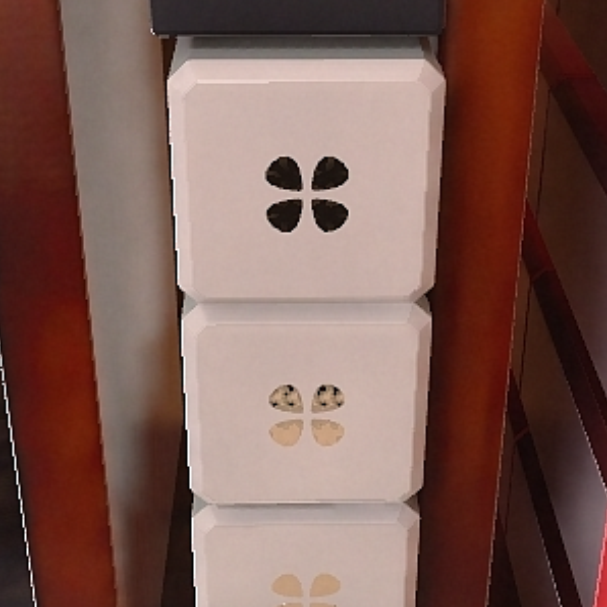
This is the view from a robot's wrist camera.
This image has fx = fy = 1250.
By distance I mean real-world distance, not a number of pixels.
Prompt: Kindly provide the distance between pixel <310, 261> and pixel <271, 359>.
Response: 1.0 centimetres

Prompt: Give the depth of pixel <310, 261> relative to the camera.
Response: 10.2 centimetres

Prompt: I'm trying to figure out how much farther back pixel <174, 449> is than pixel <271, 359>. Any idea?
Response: 8.2 centimetres

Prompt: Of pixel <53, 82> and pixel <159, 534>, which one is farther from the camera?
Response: pixel <159, 534>

